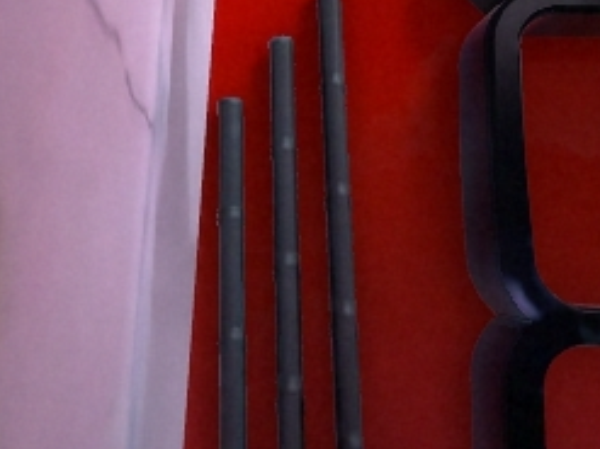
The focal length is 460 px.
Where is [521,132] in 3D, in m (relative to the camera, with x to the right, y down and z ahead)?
(0.088, -0.040, 0.193)

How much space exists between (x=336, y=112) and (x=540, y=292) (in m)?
0.106

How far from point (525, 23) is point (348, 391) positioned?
170mm

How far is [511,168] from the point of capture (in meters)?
0.191

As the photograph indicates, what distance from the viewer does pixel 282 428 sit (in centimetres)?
18.8

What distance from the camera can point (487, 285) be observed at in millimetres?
200

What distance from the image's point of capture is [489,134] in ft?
0.631

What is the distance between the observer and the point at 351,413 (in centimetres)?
19.1

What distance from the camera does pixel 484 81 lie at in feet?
0.641

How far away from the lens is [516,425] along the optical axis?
0.184 meters

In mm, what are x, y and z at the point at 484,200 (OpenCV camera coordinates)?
(74, -12, 195)

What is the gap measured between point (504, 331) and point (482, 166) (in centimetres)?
6.6

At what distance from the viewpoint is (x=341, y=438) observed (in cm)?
19.1

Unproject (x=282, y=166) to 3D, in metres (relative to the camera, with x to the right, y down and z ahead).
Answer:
(-0.008, -0.027, 0.194)

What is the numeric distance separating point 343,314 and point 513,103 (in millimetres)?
111

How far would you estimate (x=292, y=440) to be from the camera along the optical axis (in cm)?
18.7
